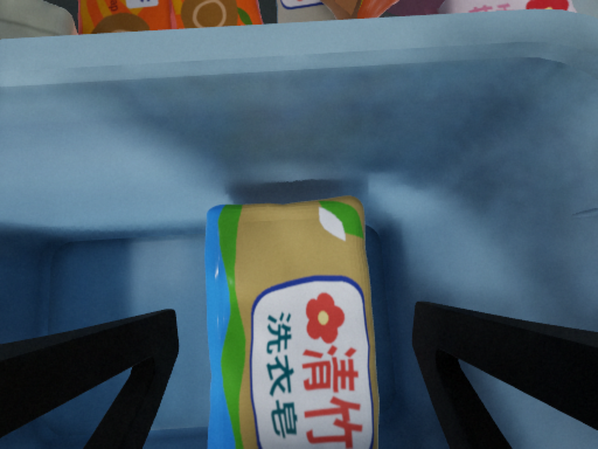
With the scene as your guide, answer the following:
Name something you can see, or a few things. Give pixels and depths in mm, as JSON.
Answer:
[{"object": "brown soap pack", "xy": [264, 269], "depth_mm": 112}]

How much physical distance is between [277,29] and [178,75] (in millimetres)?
23

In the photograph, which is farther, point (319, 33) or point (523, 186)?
point (523, 186)

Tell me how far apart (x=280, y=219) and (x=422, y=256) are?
89 millimetres

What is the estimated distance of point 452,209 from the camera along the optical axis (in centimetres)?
13.2

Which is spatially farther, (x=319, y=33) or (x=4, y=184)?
(x=4, y=184)

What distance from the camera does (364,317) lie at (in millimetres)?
112

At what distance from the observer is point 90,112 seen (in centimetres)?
7.5

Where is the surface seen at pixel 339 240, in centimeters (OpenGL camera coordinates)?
(1.5, -0.6, -11.5)

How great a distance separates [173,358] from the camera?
87 millimetres

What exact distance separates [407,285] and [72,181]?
0.17 m

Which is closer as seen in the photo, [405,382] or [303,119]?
[303,119]

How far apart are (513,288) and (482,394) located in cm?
4.9

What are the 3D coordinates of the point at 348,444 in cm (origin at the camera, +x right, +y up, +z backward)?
(1.8, -7.8, -10.7)

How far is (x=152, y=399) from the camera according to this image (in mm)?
75

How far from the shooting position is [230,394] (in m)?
0.11

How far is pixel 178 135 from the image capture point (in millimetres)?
88

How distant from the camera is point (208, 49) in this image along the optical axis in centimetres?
6.3
